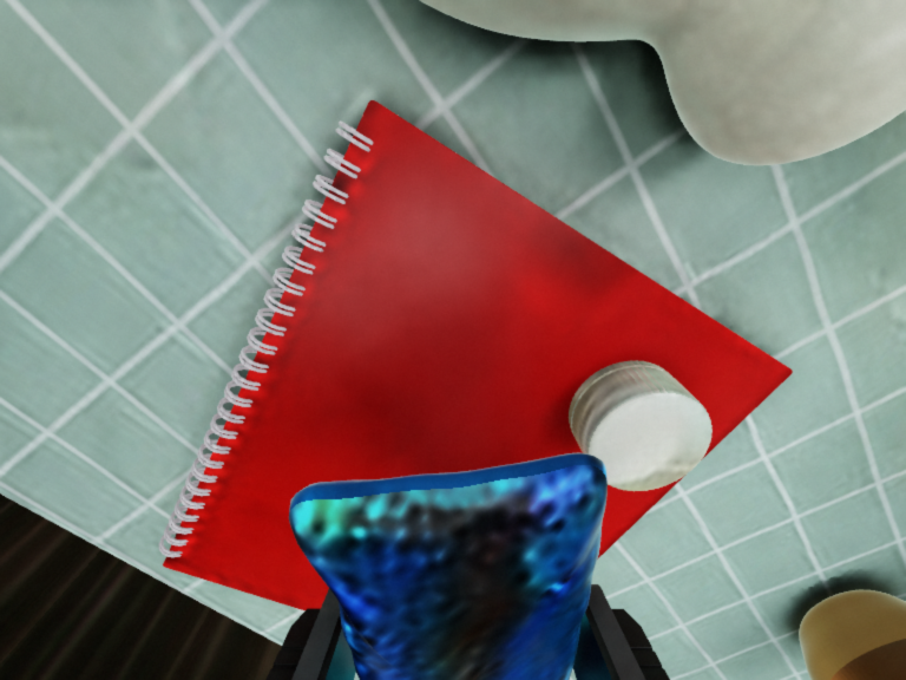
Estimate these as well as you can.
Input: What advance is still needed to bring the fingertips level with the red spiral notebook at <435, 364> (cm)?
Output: 4.3
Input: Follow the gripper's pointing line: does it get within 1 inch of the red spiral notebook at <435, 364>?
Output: Nope
